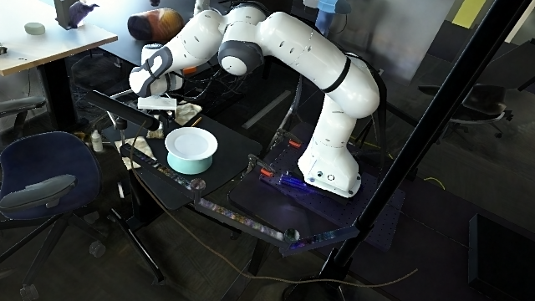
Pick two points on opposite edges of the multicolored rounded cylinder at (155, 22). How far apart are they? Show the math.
True size ≈ 20.4 cm
Edges: (155, 10), (155, 40)
Size in pixels = 40 - 10 = 30 px
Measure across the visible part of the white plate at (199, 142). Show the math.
True size ≈ 18.8 cm
Edges: (165, 143), (217, 143)
Size in pixels = 217 - 165 = 52 px
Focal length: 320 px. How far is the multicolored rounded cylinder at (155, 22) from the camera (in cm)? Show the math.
Depth = focal length × true size / size in pixels = 320 × 20.4 / 30 = 217.6 cm
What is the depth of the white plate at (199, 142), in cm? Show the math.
Depth = focal length × true size / size in pixels = 320 × 18.8 / 52 = 115.7 cm
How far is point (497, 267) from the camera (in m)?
0.96
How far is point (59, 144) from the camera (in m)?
1.45
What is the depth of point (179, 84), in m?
1.12
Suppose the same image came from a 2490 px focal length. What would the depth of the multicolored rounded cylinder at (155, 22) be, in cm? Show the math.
Depth = focal length × true size / size in pixels = 2490 × 20.4 / 30 = 1693.2 cm
